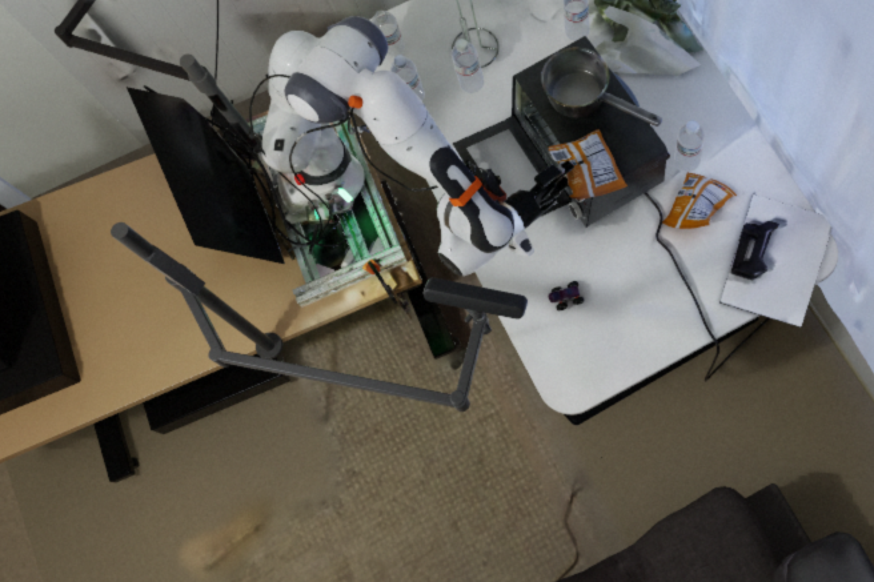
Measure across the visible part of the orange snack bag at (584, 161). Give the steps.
Actual span ~ 13.9 cm
Opposite edges: (576, 141), (600, 195)
Span in pixels = sqrt((600 - 576)**2 + (195 - 141)**2) = 59 px
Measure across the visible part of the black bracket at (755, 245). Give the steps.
Actual span ~ 13.7 cm
Opposite edges: (746, 278), (762, 224)
Span in pixels = sqrt((762 - 746)**2 + (278 - 224)**2) = 56 px
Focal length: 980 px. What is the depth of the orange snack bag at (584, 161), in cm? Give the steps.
Depth = focal length * actual span / span in pixels = 980 * 13.9 / 59 = 230.9 cm
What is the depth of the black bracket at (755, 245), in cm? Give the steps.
Depth = focal length * actual span / span in pixels = 980 * 13.7 / 56 = 239.8 cm
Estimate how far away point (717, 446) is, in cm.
292.8
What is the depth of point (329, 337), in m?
3.07
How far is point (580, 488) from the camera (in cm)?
289.5
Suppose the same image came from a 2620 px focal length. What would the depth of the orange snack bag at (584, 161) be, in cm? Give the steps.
Depth = focal length * actual span / span in pixels = 2620 * 13.9 / 59 = 617.3 cm
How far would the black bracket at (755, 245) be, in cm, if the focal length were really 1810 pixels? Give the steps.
Depth = focal length * actual span / span in pixels = 1810 * 13.7 / 56 = 442.8 cm
